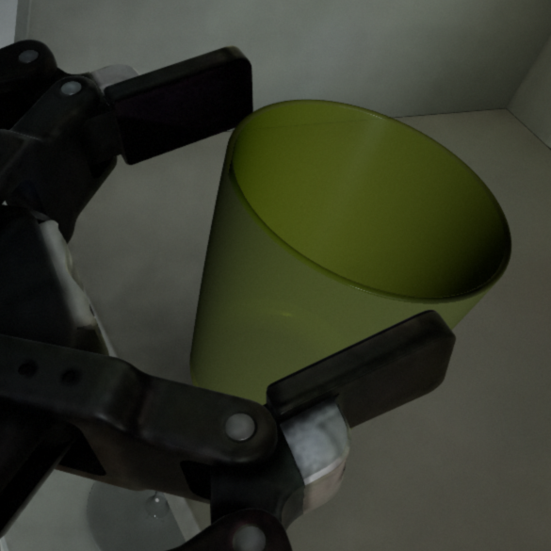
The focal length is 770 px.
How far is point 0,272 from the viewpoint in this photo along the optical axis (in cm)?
15.5

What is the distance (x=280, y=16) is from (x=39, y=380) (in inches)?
8.71

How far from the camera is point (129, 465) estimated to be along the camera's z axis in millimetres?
143

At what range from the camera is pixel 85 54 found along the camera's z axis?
0.277 meters

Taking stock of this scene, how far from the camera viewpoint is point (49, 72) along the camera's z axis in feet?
0.635

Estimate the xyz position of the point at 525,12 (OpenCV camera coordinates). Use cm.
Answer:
(12.6, -13.3, 39.0)

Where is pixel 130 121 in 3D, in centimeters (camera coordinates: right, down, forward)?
(-3.6, -3.9, 19.1)

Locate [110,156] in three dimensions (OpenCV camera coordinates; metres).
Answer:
(-0.043, -0.031, 0.198)

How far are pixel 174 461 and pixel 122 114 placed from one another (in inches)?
3.63

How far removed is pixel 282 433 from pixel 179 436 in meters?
0.019

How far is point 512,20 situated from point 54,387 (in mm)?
337

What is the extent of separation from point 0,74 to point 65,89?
0.020m

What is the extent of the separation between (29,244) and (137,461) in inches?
2.04

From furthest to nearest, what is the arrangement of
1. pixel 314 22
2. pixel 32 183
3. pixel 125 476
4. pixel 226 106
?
pixel 314 22 > pixel 226 106 > pixel 32 183 > pixel 125 476

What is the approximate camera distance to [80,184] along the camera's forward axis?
0.190m

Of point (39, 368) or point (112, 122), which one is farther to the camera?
point (112, 122)

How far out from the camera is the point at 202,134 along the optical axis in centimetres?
20.5

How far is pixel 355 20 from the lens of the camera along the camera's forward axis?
0.334 metres

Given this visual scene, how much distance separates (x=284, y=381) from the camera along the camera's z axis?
0.138 metres

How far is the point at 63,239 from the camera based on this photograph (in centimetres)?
16.2

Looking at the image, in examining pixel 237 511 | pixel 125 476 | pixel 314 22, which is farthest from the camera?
pixel 314 22

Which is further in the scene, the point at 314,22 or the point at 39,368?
the point at 314,22

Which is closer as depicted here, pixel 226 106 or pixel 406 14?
pixel 226 106
